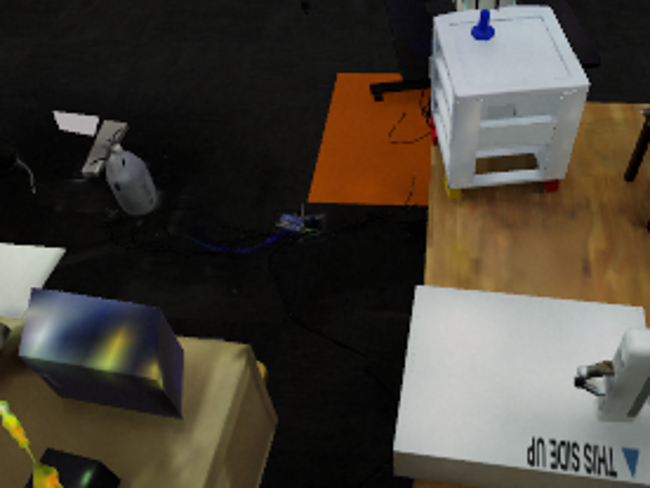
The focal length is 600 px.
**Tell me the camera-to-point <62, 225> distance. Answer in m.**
Close to 2.55 m.

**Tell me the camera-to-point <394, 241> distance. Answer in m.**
Close to 2.31 m.

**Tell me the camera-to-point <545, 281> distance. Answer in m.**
Close to 1.25 m.

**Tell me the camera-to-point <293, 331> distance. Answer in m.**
Close to 2.09 m.

